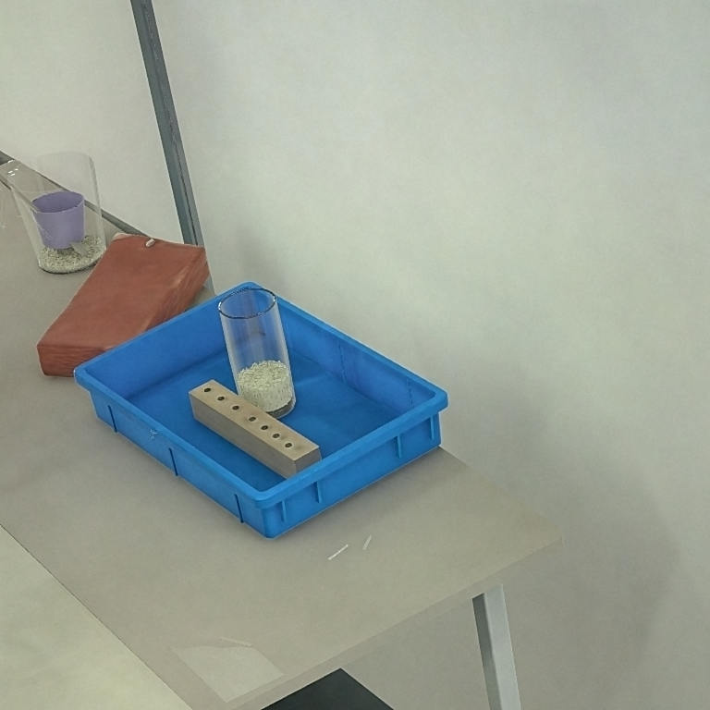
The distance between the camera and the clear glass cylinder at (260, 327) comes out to 232 centimeters.
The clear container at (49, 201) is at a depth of 267 centimeters.
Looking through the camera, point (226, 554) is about 219 centimeters away.
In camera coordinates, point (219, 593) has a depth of 214 centimeters.
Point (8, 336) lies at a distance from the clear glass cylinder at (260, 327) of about 44 centimeters.
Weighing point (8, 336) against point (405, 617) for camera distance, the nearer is point (405, 617).
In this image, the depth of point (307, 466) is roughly 226 centimeters.
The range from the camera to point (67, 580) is 220 centimeters.
